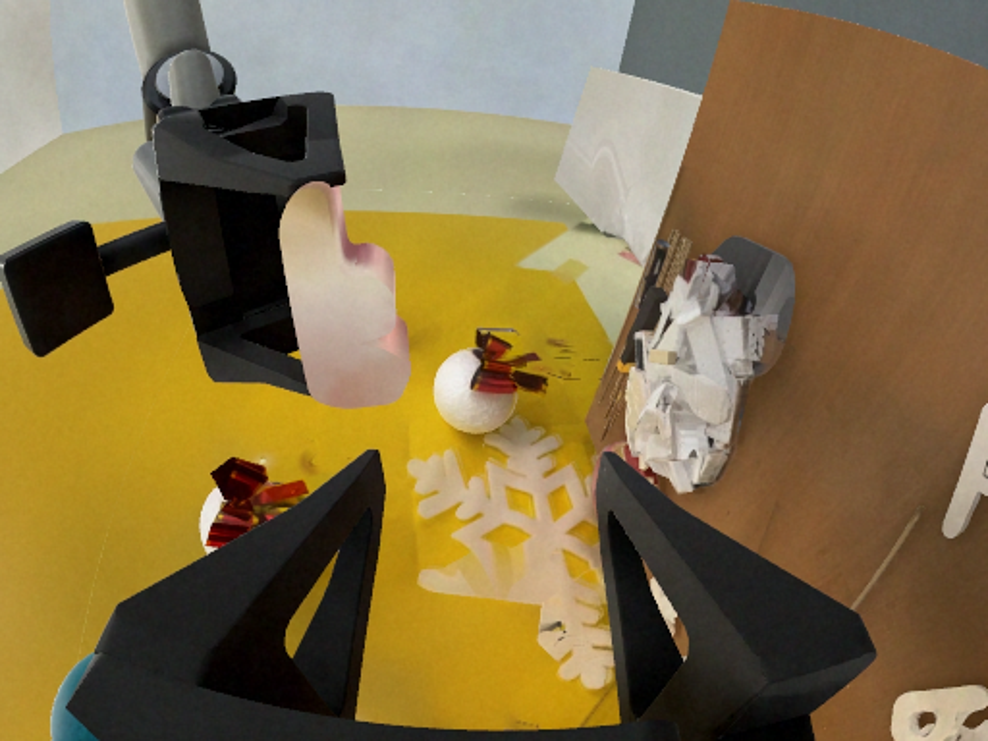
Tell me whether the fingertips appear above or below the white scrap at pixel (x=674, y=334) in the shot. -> below
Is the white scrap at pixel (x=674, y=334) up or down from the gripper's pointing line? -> down
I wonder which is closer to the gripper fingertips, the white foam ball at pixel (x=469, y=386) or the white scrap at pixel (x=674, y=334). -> the white scrap
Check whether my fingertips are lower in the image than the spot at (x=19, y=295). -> yes
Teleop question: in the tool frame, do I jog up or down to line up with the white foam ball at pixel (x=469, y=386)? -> down
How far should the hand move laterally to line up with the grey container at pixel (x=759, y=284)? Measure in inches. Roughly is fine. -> 7 inches to the right
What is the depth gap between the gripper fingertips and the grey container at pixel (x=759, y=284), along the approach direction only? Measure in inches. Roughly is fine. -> 7 inches
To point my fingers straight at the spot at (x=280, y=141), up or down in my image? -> up
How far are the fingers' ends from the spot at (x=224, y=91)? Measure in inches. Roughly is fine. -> 11 inches
